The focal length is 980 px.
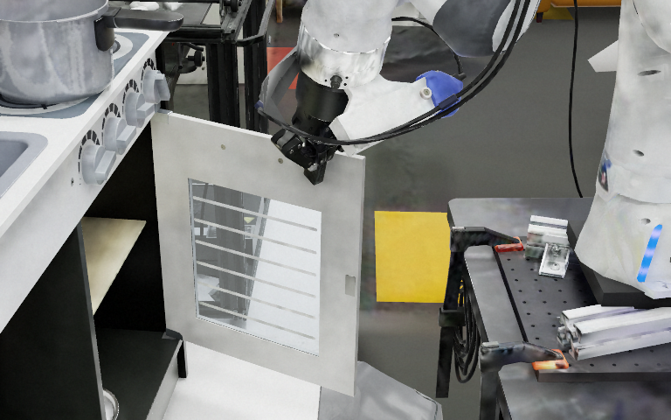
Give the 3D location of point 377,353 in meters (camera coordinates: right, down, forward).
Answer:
(0.127, 0.429, 2.927)

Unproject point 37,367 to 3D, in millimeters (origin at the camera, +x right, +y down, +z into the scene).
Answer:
(-316, 167, 1038)

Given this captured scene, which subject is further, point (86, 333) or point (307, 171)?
point (307, 171)

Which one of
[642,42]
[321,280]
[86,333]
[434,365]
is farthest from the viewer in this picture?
[434,365]

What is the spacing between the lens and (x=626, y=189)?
3.637ft

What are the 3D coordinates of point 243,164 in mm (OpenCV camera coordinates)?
(-111, -54, 1181)

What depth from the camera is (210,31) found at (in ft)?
4.274

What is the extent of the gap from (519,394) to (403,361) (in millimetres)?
1833

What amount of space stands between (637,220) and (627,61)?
17.9cm

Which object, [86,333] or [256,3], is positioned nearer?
[86,333]

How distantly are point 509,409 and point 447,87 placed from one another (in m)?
0.354

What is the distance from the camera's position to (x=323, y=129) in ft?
3.374

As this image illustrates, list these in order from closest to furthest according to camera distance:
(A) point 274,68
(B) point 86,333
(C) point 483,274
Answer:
(A) point 274,68, (B) point 86,333, (C) point 483,274

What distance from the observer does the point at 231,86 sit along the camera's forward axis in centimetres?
134.7

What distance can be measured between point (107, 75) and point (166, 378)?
481mm

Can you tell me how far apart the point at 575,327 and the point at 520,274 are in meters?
0.182

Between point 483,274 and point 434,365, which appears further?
point 434,365

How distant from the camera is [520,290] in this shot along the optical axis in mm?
1237

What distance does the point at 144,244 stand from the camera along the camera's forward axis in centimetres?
131.6

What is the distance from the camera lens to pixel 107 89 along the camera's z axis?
39.21 inches

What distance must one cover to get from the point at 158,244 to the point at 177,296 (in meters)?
0.076

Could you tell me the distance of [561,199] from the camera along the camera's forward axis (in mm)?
1485

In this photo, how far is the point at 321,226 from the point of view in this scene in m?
1.166
